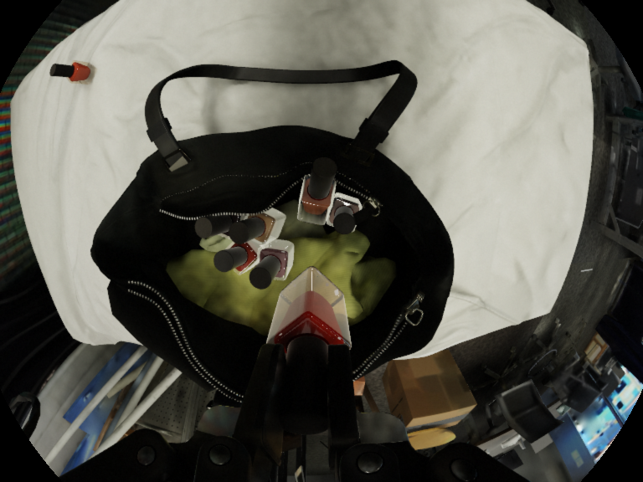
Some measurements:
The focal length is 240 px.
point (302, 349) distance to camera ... 8 cm
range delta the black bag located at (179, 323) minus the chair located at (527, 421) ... -72 cm
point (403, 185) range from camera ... 17 cm
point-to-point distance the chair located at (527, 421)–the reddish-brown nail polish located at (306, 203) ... 197 cm
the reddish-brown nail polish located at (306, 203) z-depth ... 19 cm
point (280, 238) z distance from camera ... 25 cm
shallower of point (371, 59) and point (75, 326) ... point (371, 59)
